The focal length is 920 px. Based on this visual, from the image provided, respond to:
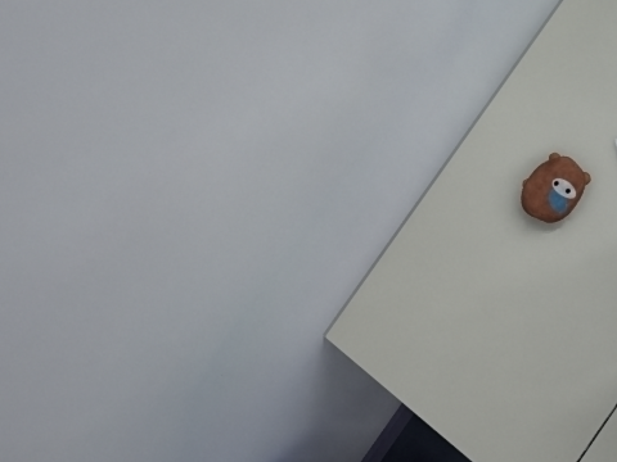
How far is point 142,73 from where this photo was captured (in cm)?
73.0

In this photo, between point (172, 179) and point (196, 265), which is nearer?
point (172, 179)

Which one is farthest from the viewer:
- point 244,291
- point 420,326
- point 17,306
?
point 420,326

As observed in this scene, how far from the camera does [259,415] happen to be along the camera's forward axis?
4.396 ft

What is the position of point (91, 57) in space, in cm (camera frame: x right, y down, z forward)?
(-15.7, -12.7, 67.9)

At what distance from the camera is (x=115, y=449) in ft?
3.462

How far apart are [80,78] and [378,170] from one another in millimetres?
562

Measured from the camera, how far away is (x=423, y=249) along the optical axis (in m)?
1.328

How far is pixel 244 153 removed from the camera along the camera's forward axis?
912 millimetres

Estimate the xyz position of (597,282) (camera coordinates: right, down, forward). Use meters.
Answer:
(0.394, 0.072, 1.230)

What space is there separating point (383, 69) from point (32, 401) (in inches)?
19.99

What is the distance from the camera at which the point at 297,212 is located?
107.2cm

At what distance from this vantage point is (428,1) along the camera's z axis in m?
1.028

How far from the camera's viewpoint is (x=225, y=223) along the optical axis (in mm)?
960

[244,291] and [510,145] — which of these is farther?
[510,145]

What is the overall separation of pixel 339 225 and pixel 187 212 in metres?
0.332

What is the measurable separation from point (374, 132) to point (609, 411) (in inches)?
19.06

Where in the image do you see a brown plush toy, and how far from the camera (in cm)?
(553,191), 123.0 cm
